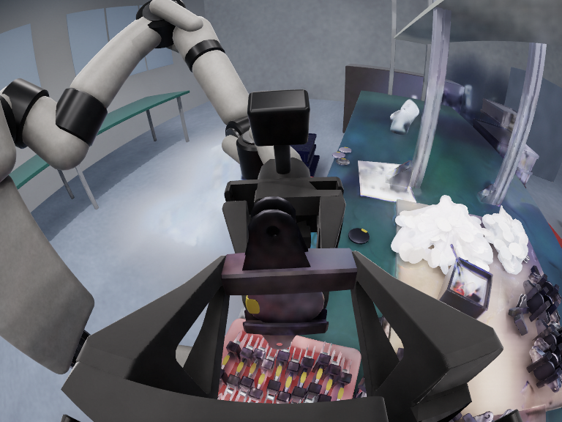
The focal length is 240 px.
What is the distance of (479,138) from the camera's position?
1.148 m

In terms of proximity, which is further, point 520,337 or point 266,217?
point 520,337

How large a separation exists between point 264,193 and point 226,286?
10.3 cm

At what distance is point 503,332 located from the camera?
290mm

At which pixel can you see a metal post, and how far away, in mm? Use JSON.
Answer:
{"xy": [440, 36], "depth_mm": 419}

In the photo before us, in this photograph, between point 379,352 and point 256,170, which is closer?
point 379,352

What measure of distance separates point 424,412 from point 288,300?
111 millimetres

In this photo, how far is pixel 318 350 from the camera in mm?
322

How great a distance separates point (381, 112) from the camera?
1.434 meters

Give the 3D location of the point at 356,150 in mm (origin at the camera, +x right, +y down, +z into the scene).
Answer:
(309, -246, 940)

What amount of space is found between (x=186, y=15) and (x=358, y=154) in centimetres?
78.5

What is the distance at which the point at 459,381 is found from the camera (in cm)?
4.0

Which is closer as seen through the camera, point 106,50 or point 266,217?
point 266,217

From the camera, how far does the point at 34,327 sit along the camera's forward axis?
18.2 centimetres

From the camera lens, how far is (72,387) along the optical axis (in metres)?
0.029

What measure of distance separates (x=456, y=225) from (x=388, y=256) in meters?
0.202

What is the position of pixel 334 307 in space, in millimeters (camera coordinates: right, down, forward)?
(99, 177, 415)

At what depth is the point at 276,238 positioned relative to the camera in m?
0.092
